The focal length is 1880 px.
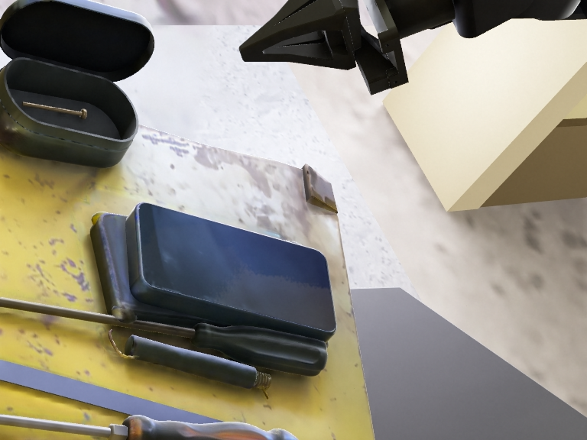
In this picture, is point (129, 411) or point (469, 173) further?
point (469, 173)

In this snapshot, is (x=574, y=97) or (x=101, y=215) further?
(x=574, y=97)

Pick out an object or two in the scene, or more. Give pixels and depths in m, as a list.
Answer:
- dark rounded rectangular slab (291, 292): 1.222 m
- black handled long screwdriver (254, 343): 1.193 m
- long flat hacksaw blade (36, 376): 1.108 m
- long screw (84, 112): 1.261 m

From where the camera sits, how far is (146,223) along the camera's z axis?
1.192m

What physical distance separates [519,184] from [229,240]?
110.4 centimetres

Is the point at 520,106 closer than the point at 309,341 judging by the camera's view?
No

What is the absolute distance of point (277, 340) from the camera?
3.944 ft

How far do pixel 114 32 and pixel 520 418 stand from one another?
622 mm

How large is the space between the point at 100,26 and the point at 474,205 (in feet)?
3.571

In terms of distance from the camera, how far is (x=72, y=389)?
1.117m

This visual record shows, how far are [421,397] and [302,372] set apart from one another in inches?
16.94

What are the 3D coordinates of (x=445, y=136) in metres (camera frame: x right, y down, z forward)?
(0.181, -0.100, 2.236)

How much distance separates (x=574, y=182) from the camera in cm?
235.5

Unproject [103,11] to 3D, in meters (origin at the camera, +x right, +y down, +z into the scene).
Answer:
(-0.123, -0.135, 1.217)

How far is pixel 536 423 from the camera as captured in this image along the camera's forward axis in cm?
168.8

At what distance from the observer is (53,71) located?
48.98 inches

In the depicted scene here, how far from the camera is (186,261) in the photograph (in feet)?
3.902

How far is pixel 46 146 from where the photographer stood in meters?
1.214
